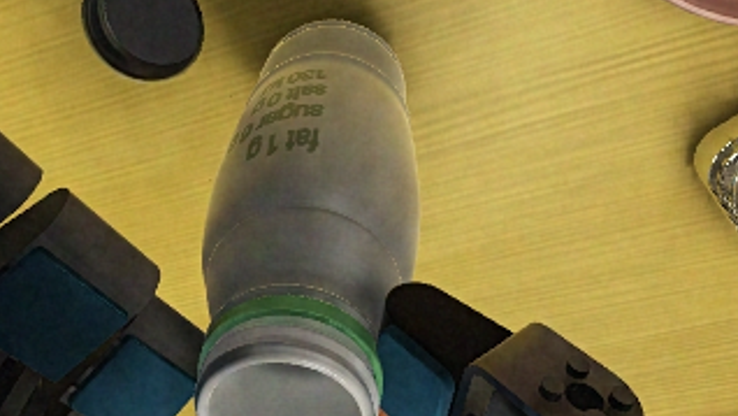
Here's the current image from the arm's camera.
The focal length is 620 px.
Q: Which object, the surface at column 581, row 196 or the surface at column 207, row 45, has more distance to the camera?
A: I think the surface at column 581, row 196.
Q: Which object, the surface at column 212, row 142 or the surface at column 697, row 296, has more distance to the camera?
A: I think the surface at column 697, row 296.
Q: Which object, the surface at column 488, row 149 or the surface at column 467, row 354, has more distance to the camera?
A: I think the surface at column 488, row 149.
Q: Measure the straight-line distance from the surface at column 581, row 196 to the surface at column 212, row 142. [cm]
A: Approximately 19.9 centimeters.
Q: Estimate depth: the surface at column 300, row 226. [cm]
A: The depth is 14.3 centimeters.
